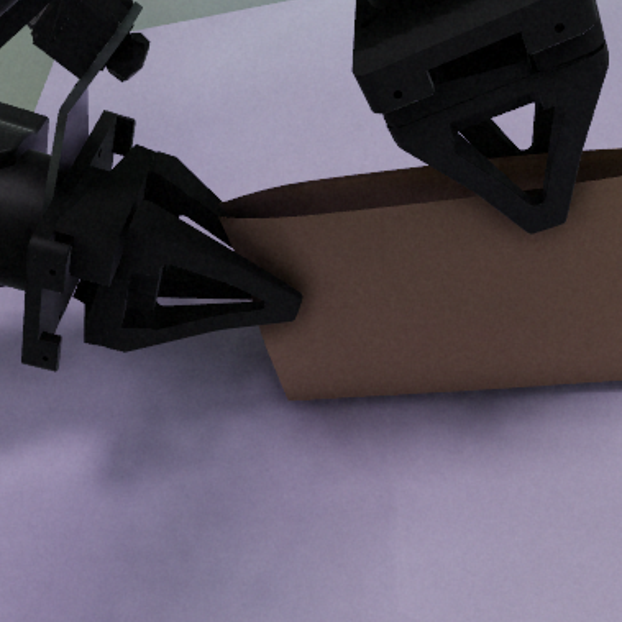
> hey which is further back, pixel (45, 38) or pixel (493, 498)
Pixel (493, 498)
> Tell me whether pixel (302, 588) is closer to the camera than pixel (81, 322).
Yes
> From the camera's point of view, is pixel (565, 96) or pixel (343, 498) farther away?
Pixel (343, 498)
> Tell me how far into the scene pixel (458, 480) sits, measured from the camera. (Unit: millimeters)
About 343mm
